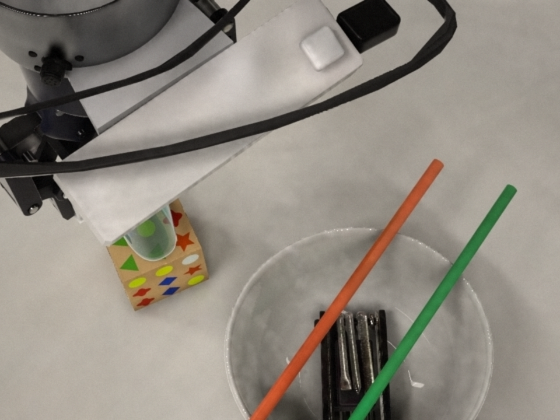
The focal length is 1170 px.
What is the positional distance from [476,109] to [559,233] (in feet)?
0.351

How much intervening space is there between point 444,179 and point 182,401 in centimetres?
23.3

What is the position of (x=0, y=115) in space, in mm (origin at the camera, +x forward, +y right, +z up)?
(373, -89, 30)

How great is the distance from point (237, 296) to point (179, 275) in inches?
1.77

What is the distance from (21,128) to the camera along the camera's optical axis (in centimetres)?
55.9

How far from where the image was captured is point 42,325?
2.521ft

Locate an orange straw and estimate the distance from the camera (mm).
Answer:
(277, 389), 653 mm

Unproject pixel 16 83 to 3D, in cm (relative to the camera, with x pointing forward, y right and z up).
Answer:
(84.6, -19.0, 9.1)

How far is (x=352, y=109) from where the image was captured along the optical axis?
83.0cm

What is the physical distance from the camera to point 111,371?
75.4cm

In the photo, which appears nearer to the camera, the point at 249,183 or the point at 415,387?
the point at 415,387

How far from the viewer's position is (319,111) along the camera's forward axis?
47.9 cm

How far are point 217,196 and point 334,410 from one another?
17.8 centimetres

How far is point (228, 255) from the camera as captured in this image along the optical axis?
785mm

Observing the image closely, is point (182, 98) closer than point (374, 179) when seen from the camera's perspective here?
Yes

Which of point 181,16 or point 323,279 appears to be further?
point 323,279

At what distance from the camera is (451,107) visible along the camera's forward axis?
0.829 m

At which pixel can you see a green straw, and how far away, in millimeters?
(486, 225), 691 millimeters

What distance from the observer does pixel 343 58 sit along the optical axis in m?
0.496
